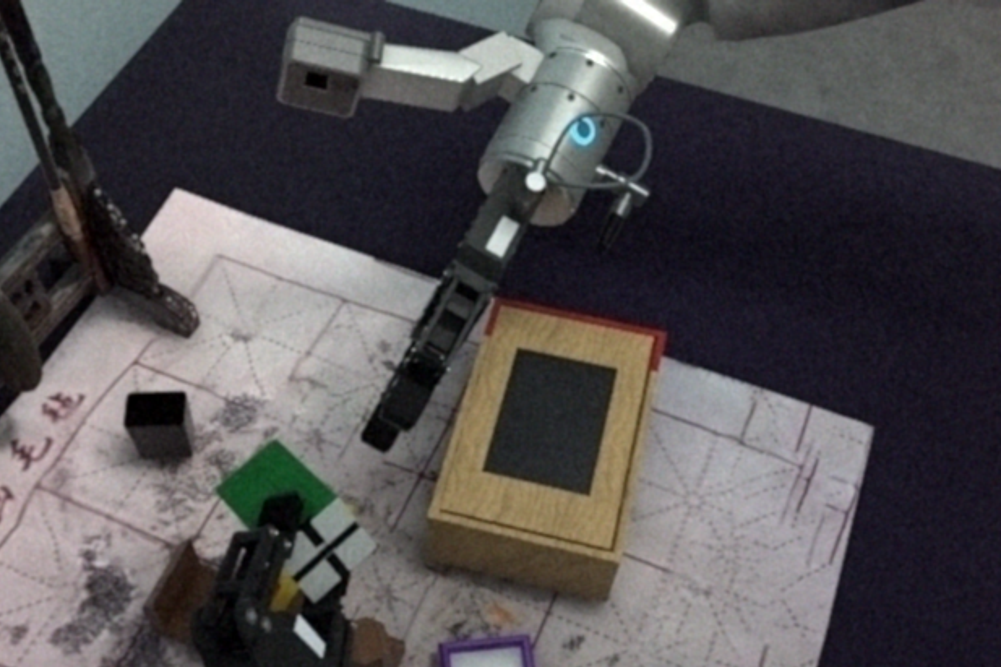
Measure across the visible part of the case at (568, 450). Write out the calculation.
Actual size ≈ 10.4 cm
Opposite edges: (456, 423), (638, 468)
Size in the image = √((638 − 456)² + (468 − 423)²) = 187 px
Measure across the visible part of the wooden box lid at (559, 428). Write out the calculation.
Actual size ≈ 9.2 cm
Opposite edges: (469, 410), (631, 444)
Size in the image = √((631 − 469)² + (444 − 410)²) = 166 px
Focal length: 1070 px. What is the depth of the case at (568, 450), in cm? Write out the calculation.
Depth = focal length × actual size ÷ size in the image = 1070 × 10.4 ÷ 187 = 59.5 cm
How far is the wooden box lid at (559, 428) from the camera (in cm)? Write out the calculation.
Depth = focal length × actual size ÷ size in the image = 1070 × 9.2 ÷ 166 = 59.3 cm
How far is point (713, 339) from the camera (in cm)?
70.0
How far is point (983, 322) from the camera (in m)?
0.706
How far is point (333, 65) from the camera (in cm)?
53.5
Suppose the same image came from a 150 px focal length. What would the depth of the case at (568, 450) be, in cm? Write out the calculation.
Depth = focal length × actual size ÷ size in the image = 150 × 10.4 ÷ 187 = 8.3 cm
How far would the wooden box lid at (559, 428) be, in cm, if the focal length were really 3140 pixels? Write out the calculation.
Depth = focal length × actual size ÷ size in the image = 3140 × 9.2 ÷ 166 = 174.0 cm
